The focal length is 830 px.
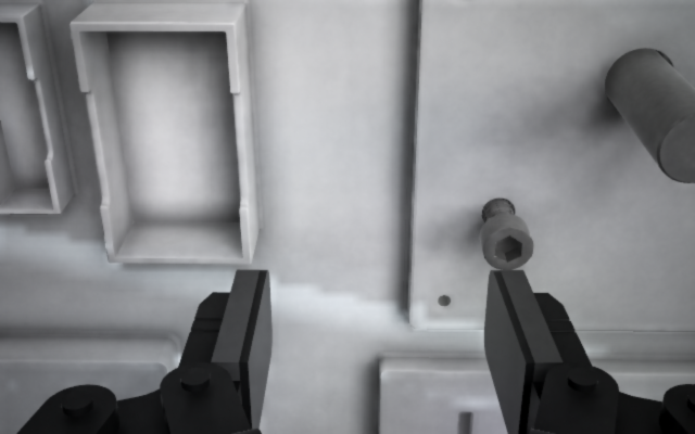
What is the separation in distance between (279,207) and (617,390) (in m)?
0.122

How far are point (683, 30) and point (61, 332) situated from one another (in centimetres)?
19.9

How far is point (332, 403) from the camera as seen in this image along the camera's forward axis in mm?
270

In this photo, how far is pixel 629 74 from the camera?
0.646ft

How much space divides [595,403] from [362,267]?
0.117m

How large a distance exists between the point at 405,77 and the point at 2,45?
0.345 ft

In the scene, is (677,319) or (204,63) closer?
(204,63)

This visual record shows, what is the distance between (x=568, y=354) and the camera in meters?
0.156

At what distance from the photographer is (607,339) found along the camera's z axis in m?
0.256

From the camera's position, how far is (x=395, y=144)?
0.226m

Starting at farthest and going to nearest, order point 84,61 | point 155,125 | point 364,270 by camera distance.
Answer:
1. point 364,270
2. point 155,125
3. point 84,61

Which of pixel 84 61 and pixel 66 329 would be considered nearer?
pixel 84 61

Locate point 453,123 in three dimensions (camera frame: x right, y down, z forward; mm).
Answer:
(27, -24, 214)

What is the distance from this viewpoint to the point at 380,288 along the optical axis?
24.8 centimetres

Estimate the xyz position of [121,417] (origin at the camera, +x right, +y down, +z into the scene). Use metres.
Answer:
(-0.038, 0.034, 0.139)

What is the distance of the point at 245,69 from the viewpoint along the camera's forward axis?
0.685 feet

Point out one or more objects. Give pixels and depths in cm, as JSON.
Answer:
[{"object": "small grey screw", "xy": [500, 237], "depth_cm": 20.8}]

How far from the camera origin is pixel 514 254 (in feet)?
0.698
